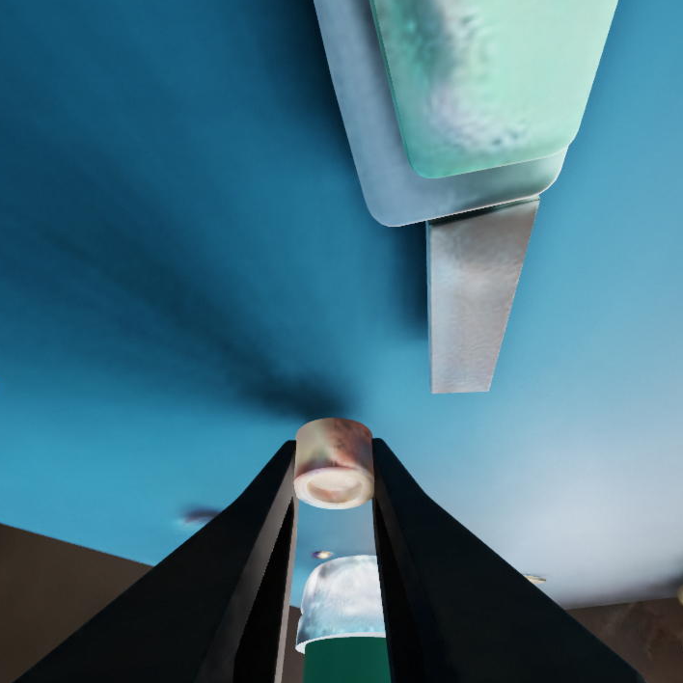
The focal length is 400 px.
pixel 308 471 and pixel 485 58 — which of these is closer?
pixel 485 58

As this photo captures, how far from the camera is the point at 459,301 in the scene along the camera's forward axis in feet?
0.23

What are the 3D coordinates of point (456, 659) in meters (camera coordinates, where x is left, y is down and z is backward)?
(-0.012, 0.033, -0.042)

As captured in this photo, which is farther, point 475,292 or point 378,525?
point 378,525

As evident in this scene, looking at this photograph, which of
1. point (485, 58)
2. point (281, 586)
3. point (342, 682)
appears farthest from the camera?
point (342, 682)

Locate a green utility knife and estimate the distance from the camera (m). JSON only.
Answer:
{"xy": [454, 92], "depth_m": 0.040}

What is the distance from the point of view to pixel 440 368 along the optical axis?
0.08 metres

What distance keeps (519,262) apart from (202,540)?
0.225 feet

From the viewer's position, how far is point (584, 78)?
40 mm

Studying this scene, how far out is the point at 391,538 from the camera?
7.7 cm

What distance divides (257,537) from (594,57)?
0.08 m

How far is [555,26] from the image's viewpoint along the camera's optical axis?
3.6cm

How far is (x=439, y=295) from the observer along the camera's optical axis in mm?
71

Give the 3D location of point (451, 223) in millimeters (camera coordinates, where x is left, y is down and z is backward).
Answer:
(-17, -18, -61)

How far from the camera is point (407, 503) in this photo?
2.94 inches

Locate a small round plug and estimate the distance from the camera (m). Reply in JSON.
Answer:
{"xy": [323, 482], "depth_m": 0.108}

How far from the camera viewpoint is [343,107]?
1.81 inches

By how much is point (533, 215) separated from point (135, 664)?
7.5cm

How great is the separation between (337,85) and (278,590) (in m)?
0.10
